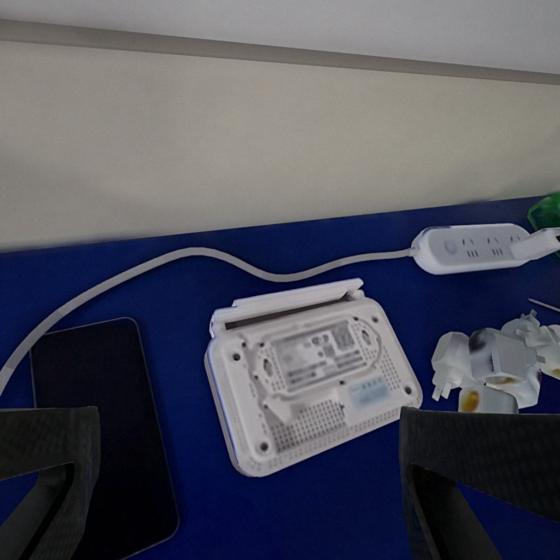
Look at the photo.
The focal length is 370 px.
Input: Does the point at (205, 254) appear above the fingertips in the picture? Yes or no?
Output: Yes.
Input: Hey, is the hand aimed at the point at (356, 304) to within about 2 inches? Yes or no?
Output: no
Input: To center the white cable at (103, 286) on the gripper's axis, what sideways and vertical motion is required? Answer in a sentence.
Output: Before approaching the white cable at (103, 286), the arm must first move 5.8 inches to the left and 0.6 inches up.
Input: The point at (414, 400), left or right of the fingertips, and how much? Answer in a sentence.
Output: Centering the tool tip on the point at (414, 400) calls for a sideways translation of 5.1 inches to the right.
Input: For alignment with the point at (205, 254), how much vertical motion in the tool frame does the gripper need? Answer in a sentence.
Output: To line the gripper up with the point at (205, 254) in its own frame, it must move 1.7 inches up.
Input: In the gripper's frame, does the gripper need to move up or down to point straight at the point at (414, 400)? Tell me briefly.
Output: Go down.
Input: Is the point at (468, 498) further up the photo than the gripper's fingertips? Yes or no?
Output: No.
